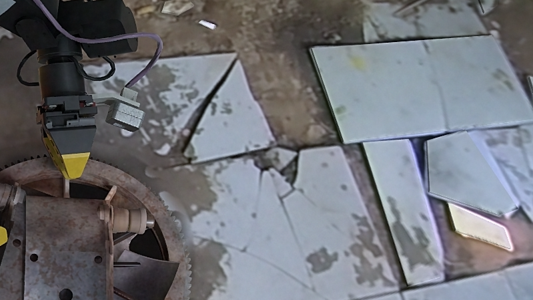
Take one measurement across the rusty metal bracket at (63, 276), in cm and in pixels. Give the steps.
True size: about 10.8 cm
Opposite edges: (24, 276), (113, 276)
Size in the image = 113 - 24 = 89 px
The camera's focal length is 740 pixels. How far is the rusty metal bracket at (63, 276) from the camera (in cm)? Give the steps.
Depth = focal length * true size / size in the image = 740 * 10.8 / 89 = 89.8 cm
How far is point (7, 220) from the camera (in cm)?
90.5
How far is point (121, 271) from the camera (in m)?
0.96
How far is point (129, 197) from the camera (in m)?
1.01
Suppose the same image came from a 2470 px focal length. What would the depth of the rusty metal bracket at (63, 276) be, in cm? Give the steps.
Depth = focal length * true size / size in the image = 2470 * 10.8 / 89 = 299.7 cm
